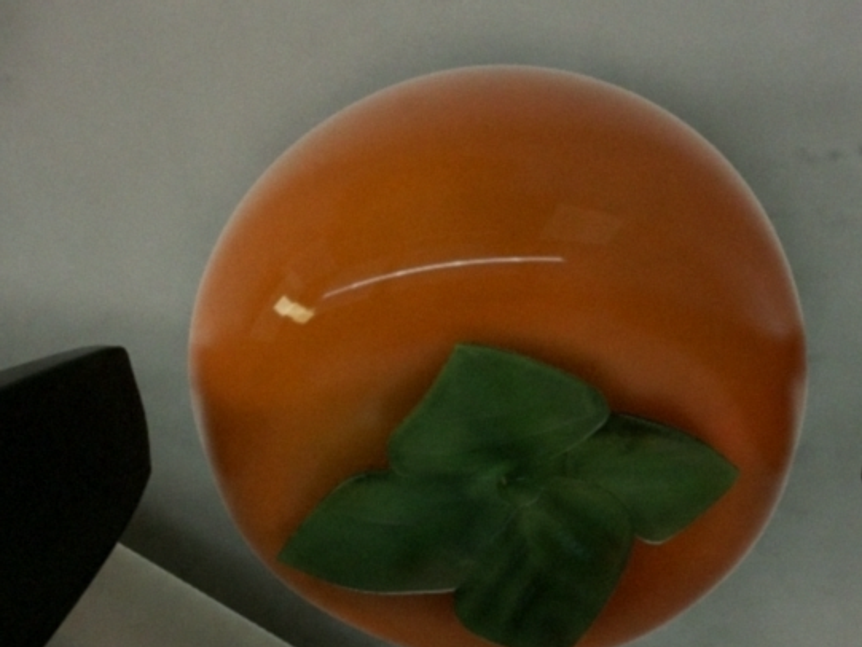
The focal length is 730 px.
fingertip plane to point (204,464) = 5.1cm.
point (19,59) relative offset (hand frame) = Left by 7.3cm, up by 4.6cm and forward by 2.9cm.
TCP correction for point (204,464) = Left by 6.8cm and down by 3.8cm.
